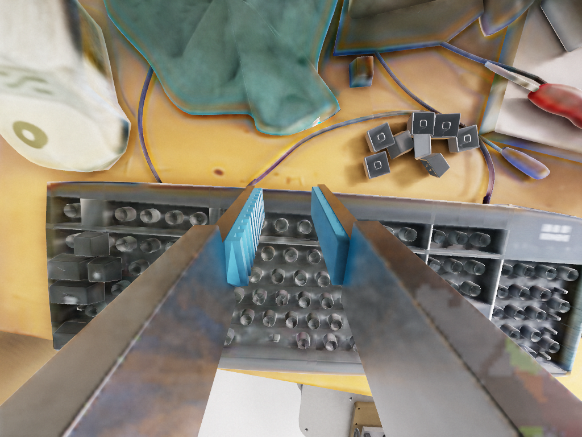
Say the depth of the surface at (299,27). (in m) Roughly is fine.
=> 0.12
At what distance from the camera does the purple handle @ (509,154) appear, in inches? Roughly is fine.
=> 6
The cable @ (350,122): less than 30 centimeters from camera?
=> yep
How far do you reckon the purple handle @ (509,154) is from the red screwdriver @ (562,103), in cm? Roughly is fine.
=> 4
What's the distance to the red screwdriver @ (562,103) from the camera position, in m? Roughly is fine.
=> 0.12
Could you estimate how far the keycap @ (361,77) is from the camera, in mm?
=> 134
